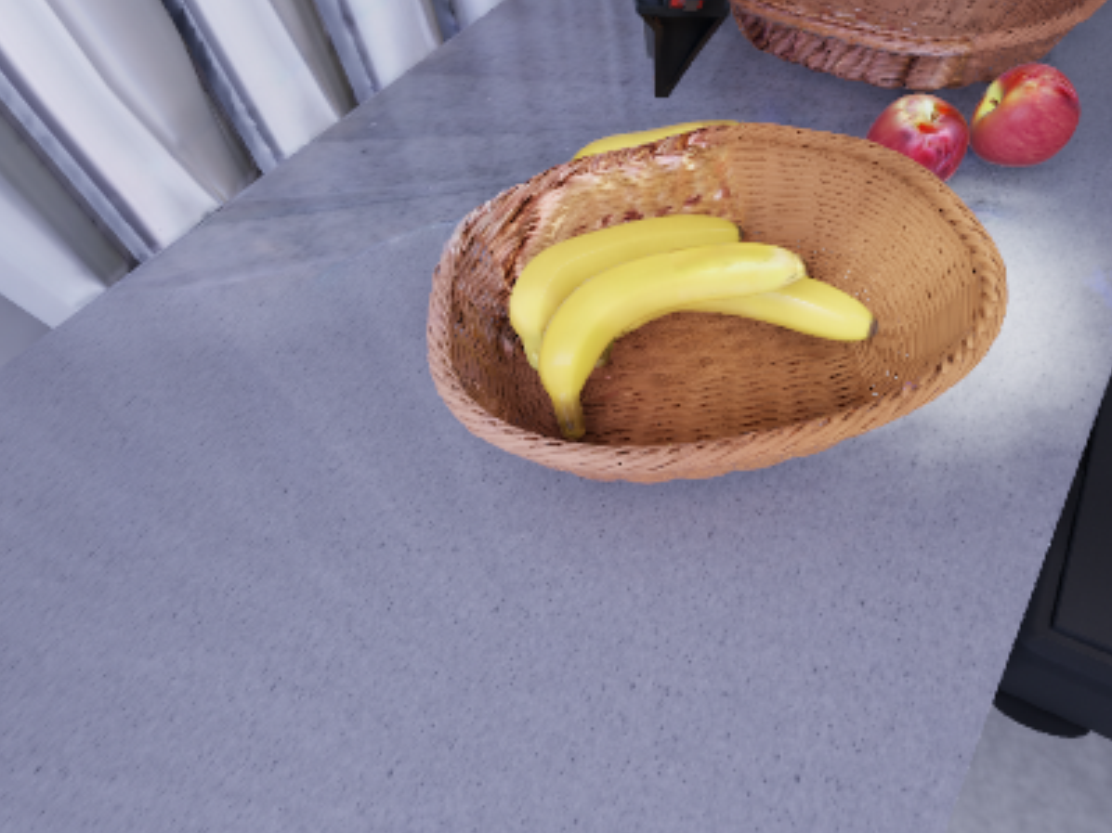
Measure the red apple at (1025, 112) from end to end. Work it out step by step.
True span ≈ 7.6 cm
Edges: (1025, 64), (1025, 167)
Span in pixels = 167 − 64 = 103 px
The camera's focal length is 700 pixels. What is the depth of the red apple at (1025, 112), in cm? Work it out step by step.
Distance from the camera = focal length × true span ÷ span in pixels = 700 × 7.6 ÷ 103 = 51.7 cm
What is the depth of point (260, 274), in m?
0.63
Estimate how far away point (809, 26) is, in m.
0.63
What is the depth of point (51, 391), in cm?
57.8
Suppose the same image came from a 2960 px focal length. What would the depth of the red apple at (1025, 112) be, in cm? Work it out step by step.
Distance from the camera = focal length × true span ÷ span in pixels = 2960 × 7.6 ÷ 103 = 218.4 cm
